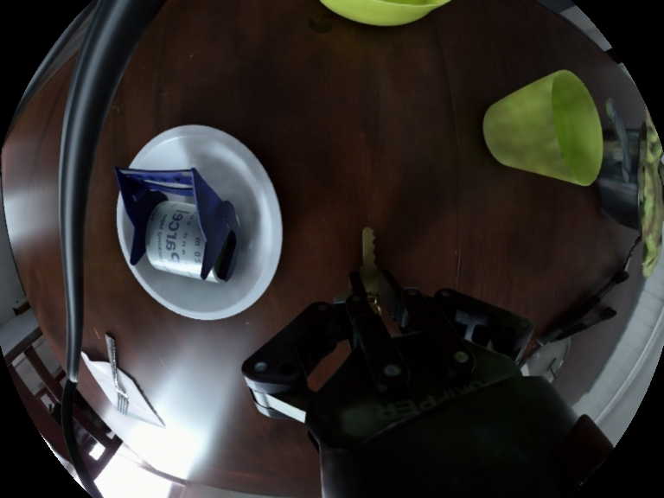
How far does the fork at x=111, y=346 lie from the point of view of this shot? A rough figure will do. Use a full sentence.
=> The fork at x=111, y=346 appears at a camera distance of 8 in.
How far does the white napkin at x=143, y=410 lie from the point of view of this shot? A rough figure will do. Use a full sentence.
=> The white napkin at x=143, y=410 appears at a camera distance of 10 in.
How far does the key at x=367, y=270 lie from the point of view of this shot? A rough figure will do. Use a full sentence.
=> The key at x=367, y=270 appears at a camera distance of 7 in.
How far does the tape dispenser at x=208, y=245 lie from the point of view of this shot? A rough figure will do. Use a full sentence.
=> The tape dispenser at x=208, y=245 appears at a camera distance of 5 in.
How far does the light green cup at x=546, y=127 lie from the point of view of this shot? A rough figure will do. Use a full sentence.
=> The light green cup at x=546, y=127 appears at a camera distance of 3 in.
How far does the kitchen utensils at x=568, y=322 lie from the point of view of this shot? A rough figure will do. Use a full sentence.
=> The kitchen utensils at x=568, y=322 appears at a camera distance of 8 in.
